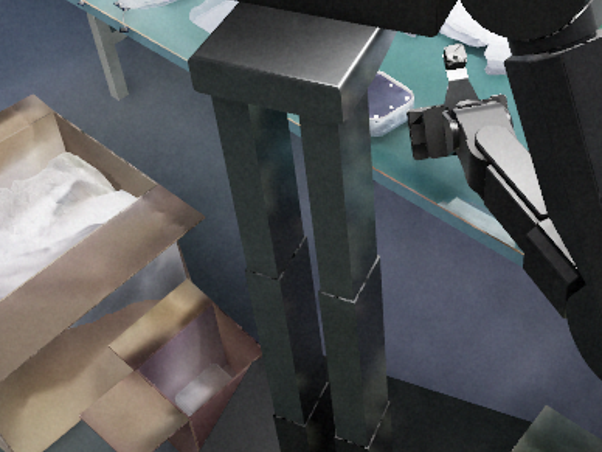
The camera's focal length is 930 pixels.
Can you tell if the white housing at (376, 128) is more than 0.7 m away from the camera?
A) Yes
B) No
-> A) Yes
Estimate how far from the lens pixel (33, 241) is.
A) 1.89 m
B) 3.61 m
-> A) 1.89 m
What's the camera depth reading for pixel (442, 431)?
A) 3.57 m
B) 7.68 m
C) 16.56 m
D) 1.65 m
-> D) 1.65 m
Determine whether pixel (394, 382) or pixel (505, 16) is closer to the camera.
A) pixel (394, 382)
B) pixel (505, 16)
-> B) pixel (505, 16)
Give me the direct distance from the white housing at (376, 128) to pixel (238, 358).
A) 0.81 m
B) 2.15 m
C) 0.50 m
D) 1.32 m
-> A) 0.81 m
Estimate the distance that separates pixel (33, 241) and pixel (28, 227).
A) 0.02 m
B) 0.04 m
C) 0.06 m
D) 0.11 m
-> C) 0.06 m
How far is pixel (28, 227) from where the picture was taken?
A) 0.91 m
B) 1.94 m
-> B) 1.94 m
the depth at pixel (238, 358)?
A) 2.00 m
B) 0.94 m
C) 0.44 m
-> A) 2.00 m
